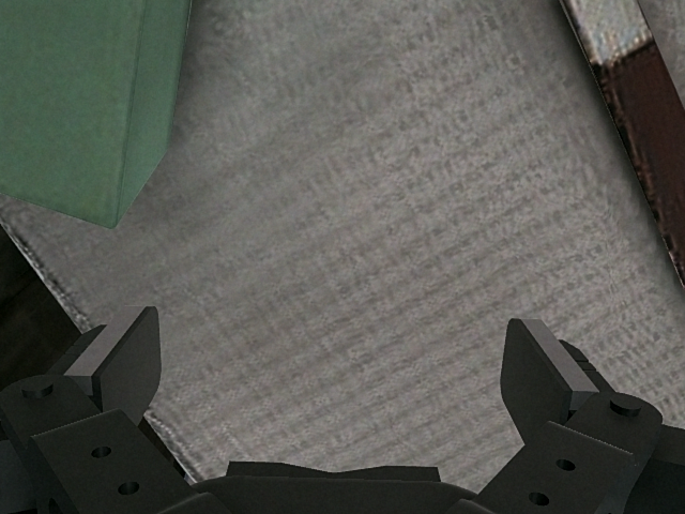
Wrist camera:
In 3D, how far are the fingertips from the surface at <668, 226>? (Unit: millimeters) Looks like 166 mm.
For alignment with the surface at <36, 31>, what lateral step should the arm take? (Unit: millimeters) For the surface at <36, 31>: 76 mm left.
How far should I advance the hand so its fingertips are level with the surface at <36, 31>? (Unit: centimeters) Around 2.4 cm to go.
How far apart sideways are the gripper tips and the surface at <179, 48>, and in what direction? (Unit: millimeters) From here, 54 mm left.
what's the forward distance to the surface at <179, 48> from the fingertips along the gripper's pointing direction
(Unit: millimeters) Still 83 mm.
